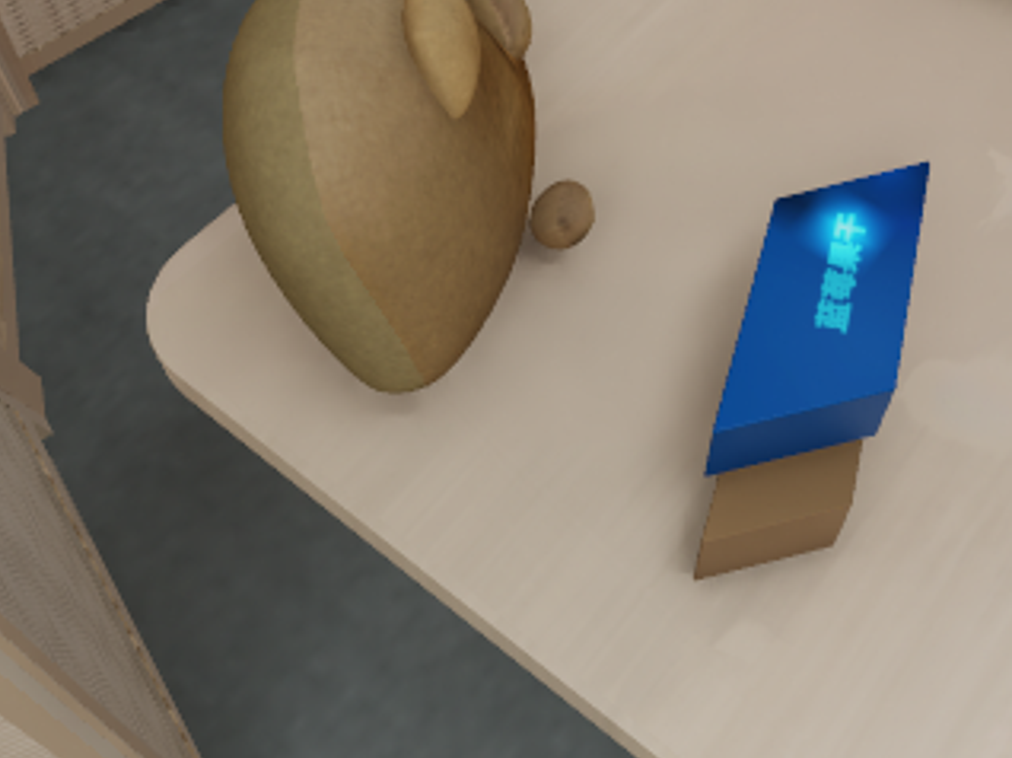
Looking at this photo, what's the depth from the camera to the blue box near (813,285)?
0.571 m

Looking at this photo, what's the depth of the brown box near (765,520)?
0.558 m

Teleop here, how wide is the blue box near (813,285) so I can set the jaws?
0.066 m

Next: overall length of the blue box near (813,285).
0.129 m

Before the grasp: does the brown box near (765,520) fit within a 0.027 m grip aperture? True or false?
false

